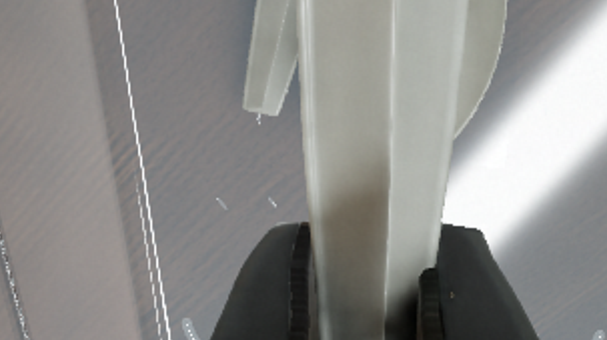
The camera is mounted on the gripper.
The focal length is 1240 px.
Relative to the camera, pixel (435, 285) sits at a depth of 8.6 centimetres.
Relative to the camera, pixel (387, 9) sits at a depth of 7.0 centimetres.
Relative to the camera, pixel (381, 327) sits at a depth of 8.6 centimetres.
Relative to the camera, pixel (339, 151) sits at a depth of 7.9 centimetres.
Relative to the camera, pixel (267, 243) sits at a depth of 9.3 centimetres.
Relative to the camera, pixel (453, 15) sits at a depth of 7.5 centimetres.
